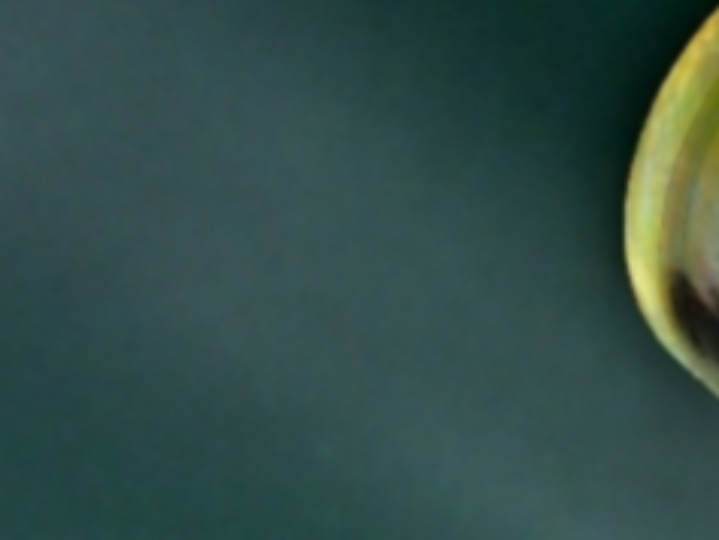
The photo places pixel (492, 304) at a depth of 18.3 centimetres.
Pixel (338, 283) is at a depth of 17.3 centimetres.
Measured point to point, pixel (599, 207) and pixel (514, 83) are 2.7 centimetres apart.
